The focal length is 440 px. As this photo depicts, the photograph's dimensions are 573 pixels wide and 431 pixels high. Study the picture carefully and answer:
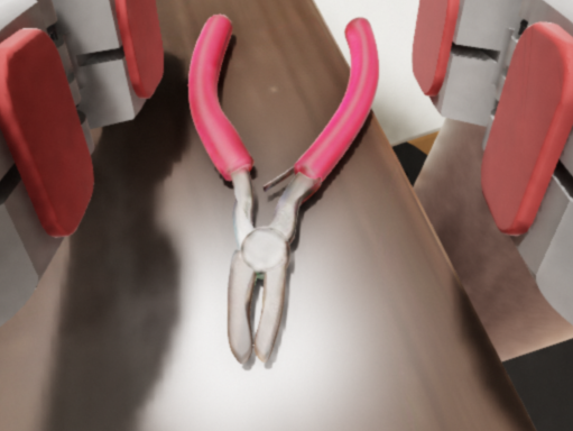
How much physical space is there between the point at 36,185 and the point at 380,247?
8.8cm

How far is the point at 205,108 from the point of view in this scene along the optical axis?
133 millimetres

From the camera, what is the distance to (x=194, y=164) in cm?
13.6

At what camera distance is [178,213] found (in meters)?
0.13

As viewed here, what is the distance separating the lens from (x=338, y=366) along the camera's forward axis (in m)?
0.11

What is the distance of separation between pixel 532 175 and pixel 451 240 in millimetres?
202

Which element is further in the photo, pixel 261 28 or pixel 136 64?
pixel 261 28

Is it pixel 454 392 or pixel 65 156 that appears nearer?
pixel 65 156

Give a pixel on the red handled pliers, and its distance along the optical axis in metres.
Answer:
[270,256], 0.114 metres

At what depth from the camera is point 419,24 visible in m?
0.13

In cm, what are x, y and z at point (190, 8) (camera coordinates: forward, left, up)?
(16.7, 3.8, 8.0)

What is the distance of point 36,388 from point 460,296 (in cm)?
11.0

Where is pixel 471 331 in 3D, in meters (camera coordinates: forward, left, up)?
(0.113, -0.047, -0.029)

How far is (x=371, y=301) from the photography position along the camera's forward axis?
11.7cm

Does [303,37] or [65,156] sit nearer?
[65,156]

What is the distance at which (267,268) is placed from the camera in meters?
0.11

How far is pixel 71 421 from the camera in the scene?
0.348 ft

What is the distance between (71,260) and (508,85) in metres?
0.12
